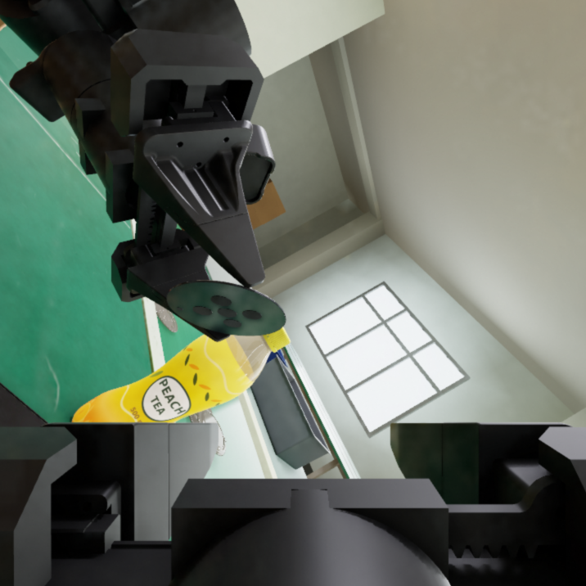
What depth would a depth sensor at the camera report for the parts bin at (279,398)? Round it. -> Around 112 cm.
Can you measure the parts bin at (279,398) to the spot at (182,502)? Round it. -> Around 109 cm.
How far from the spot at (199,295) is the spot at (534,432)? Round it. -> Around 15 cm.
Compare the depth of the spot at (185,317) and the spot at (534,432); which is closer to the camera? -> The spot at (534,432).
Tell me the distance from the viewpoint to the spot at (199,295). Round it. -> Around 19 cm.
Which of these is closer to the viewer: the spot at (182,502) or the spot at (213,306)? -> The spot at (182,502).
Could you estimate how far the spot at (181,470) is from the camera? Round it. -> Around 13 cm.
